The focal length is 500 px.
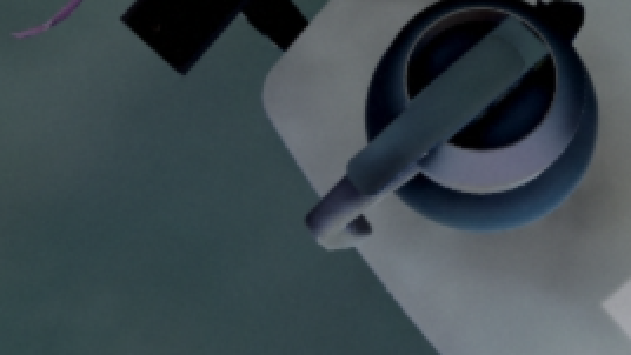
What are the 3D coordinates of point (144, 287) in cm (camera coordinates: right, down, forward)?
(-40.6, 24.5, 136.2)

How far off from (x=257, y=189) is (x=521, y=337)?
942 millimetres

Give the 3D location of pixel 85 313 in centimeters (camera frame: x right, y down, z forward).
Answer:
(-55.5, 30.9, 140.5)

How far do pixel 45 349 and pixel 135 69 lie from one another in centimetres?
73.4

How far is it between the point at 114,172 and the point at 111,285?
0.929 ft

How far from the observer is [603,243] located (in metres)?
0.390

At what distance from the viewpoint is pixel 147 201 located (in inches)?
54.48

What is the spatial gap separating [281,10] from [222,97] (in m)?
0.786

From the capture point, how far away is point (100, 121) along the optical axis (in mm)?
1453

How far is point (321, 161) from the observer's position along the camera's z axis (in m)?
0.465

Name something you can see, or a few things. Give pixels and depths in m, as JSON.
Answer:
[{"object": "blue-grey container", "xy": [483, 208], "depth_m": 0.262}]

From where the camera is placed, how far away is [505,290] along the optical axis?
1.348 ft

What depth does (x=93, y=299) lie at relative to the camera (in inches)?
55.24

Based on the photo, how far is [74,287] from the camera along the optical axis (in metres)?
1.423

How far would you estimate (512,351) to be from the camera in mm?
407
